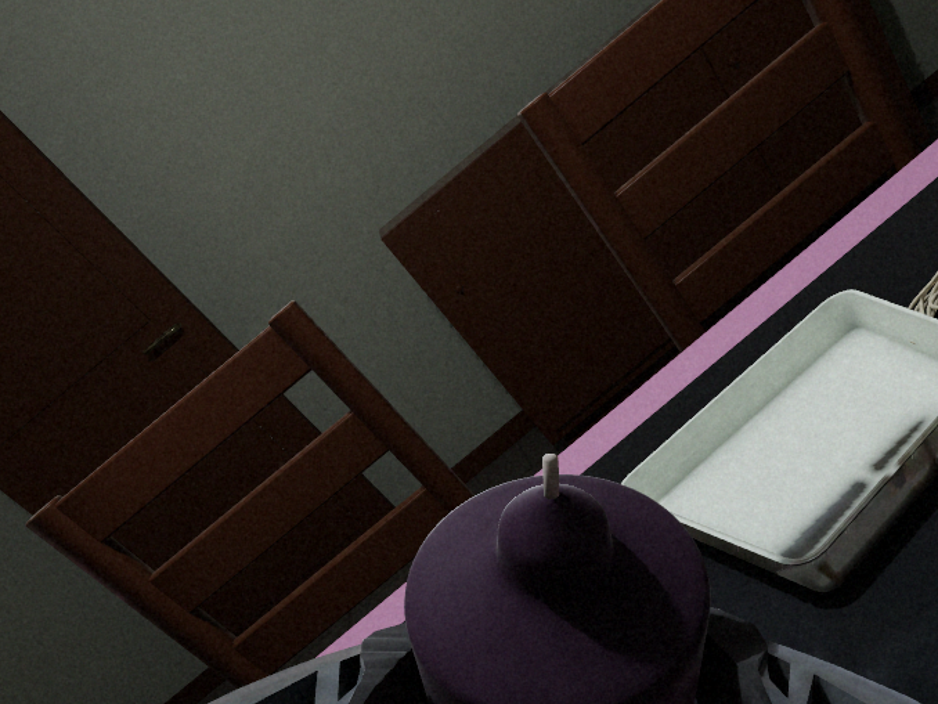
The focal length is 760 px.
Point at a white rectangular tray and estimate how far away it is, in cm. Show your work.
Location: (785, 447)
Endpoints: (718, 548), (923, 314)
Size in the image = √((923 − 718)² + (548 − 314)²) = 311 px
True size ≈ 16.1 cm
Depth = focal length × true size / size in the image = 760 × 16.1 / 311 = 39.3 cm
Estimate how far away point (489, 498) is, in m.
0.106
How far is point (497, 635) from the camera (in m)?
0.087
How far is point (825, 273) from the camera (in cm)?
54.3
